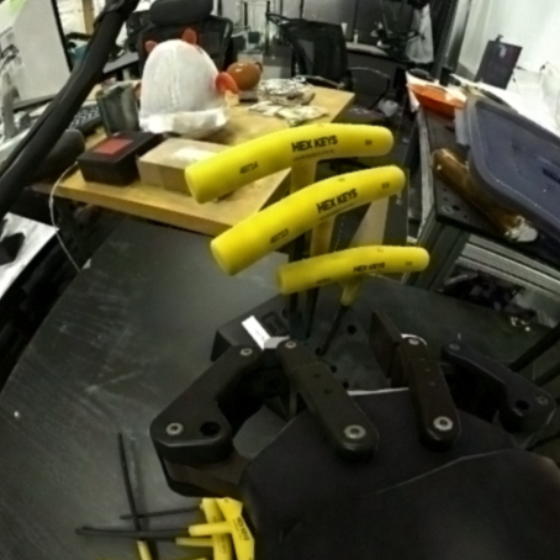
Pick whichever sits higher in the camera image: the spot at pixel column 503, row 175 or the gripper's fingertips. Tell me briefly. The spot at pixel column 503, row 175 is higher in the camera image.
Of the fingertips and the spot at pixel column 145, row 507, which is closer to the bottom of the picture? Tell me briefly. The spot at pixel column 145, row 507 is closer to the bottom edge than the fingertips.
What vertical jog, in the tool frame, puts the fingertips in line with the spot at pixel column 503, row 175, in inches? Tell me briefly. Go 4.7 inches up.
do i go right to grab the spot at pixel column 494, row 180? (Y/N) Y
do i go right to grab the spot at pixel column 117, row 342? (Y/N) N
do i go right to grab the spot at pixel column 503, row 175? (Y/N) Y
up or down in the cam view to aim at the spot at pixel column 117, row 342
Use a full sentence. It has to go down to point at the spot at pixel column 117, row 342.
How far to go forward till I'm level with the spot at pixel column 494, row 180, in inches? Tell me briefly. Approx. 5.6 inches.
